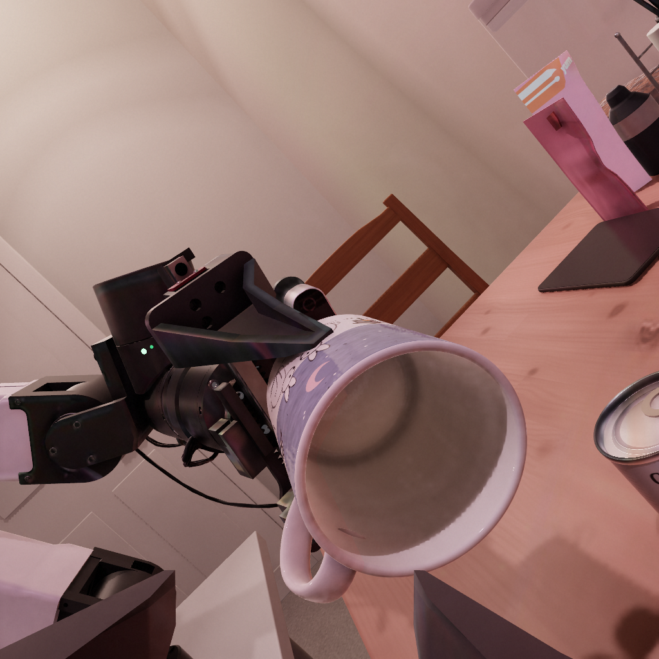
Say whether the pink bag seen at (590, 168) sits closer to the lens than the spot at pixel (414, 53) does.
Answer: Yes
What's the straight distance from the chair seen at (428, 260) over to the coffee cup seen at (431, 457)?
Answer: About 110.5 cm
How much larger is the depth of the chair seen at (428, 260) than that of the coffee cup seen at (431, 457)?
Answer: About 107.0 cm
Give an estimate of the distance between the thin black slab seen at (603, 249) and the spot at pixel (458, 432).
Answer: About 49.2 cm
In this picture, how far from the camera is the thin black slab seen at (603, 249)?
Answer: About 63.7 cm
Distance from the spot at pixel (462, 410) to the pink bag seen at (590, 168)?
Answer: About 52.6 cm
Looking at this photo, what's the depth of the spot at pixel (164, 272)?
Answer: About 27.4 cm
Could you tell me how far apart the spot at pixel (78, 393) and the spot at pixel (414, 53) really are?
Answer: About 105.9 cm
